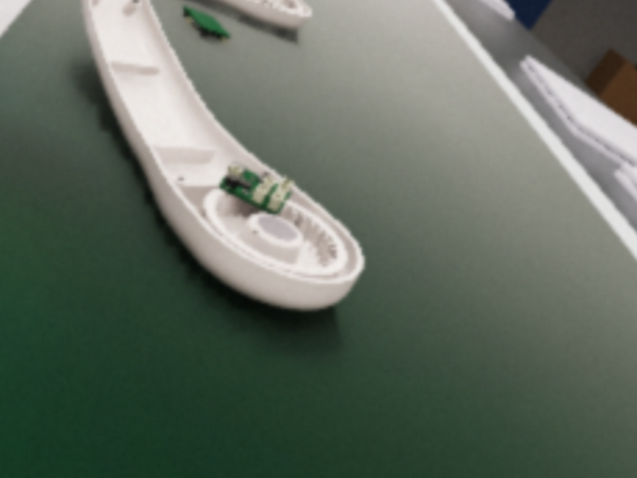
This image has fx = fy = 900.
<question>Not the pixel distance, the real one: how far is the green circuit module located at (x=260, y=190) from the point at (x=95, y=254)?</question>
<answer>approx. 0.065 m</answer>
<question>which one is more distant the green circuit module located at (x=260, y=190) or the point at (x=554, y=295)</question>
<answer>the point at (x=554, y=295)</answer>
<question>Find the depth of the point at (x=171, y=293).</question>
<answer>approx. 0.272 m</answer>
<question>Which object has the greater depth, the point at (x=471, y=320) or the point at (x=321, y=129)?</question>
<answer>the point at (x=321, y=129)</answer>
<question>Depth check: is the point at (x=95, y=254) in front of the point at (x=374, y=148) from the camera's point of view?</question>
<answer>yes</answer>
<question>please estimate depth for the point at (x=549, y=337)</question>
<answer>approx. 0.429 m</answer>
